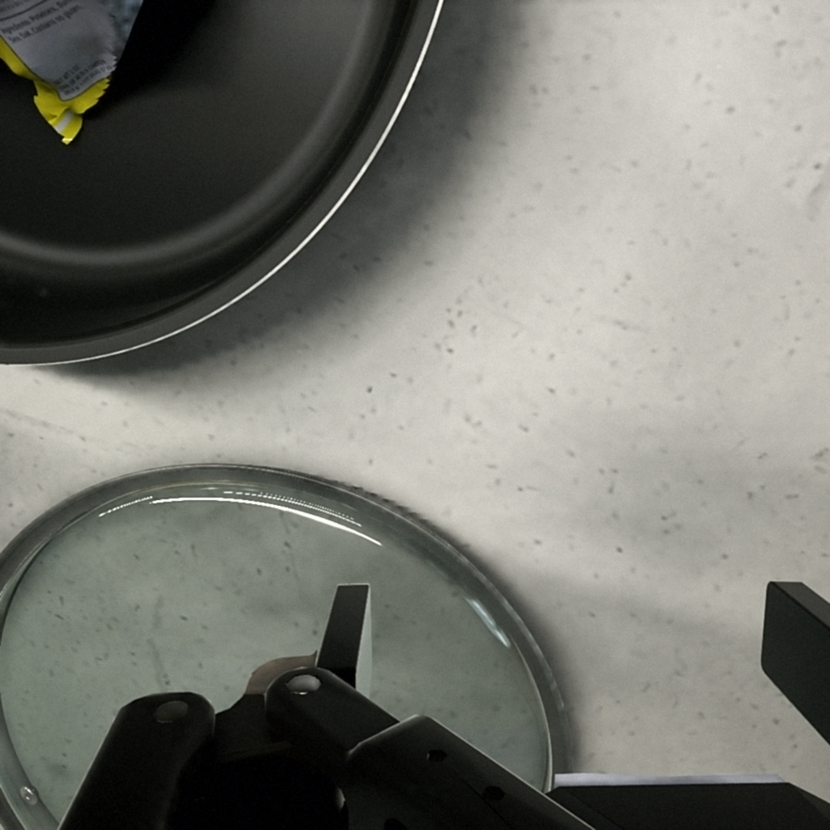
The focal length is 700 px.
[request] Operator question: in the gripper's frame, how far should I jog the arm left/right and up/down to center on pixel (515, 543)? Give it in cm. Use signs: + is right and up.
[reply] 0.7, -2.8
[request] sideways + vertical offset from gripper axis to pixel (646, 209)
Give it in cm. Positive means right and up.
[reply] 4.6, 9.8
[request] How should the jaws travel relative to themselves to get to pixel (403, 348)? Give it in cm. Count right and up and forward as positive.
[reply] -3.7, 5.0, 10.6
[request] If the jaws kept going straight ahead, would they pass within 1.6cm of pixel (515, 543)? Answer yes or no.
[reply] no
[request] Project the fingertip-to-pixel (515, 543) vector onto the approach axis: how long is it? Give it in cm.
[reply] 10.9
